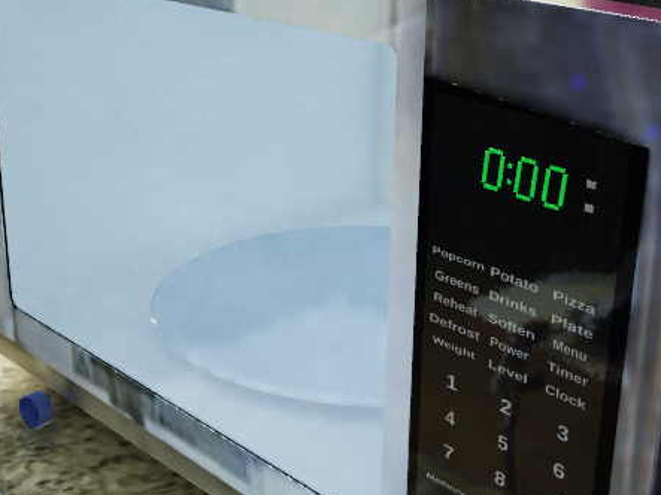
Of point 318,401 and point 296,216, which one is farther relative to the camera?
point 296,216

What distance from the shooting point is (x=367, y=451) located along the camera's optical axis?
1.658ft

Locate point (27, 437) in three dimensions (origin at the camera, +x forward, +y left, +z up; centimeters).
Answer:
(63.4, 17.6, -11.1)

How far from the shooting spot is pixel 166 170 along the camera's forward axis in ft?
2.343

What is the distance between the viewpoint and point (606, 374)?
0.312 meters

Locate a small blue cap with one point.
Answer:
[44, 412]

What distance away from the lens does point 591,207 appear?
0.301 metres

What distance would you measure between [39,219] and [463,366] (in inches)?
15.02

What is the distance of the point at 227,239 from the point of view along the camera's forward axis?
30.16 inches

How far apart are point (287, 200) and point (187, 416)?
0.947 feet

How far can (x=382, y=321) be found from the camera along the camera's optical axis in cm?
63.6

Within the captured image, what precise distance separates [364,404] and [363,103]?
13.96 inches

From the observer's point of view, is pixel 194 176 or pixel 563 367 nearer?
pixel 563 367

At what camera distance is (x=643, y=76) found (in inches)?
11.03

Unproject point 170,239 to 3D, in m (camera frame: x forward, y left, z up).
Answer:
(0.732, 0.108, 0.006)

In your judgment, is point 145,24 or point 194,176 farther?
point 194,176

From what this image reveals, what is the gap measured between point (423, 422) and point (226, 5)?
190mm

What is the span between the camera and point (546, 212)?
0.313 meters
